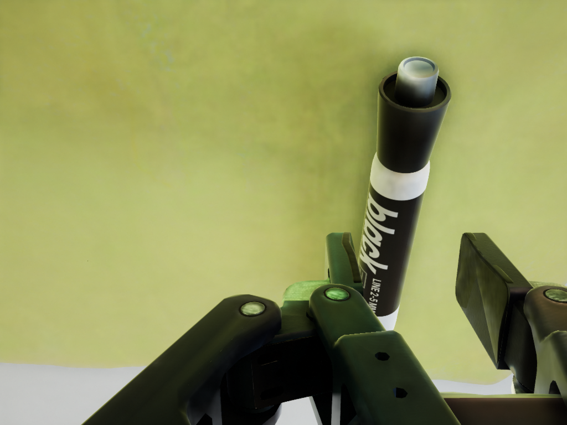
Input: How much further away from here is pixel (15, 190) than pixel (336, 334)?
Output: Approx. 94 mm.
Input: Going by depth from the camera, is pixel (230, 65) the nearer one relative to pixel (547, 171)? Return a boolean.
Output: True
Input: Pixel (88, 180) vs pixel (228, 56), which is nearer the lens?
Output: Pixel (228, 56).
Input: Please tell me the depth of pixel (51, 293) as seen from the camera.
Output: Approx. 248 mm.
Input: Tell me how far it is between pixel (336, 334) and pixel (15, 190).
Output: Approx. 145 mm.
